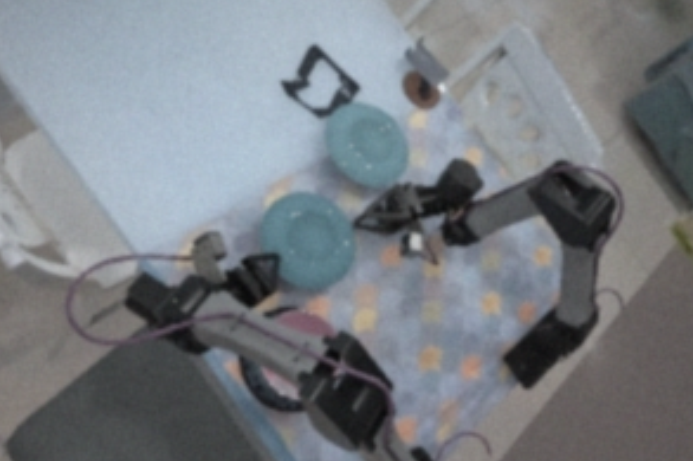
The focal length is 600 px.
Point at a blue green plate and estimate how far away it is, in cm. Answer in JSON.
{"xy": [367, 152], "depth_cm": 114.8}
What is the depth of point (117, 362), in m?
1.21
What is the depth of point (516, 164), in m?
1.42
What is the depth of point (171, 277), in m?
0.99
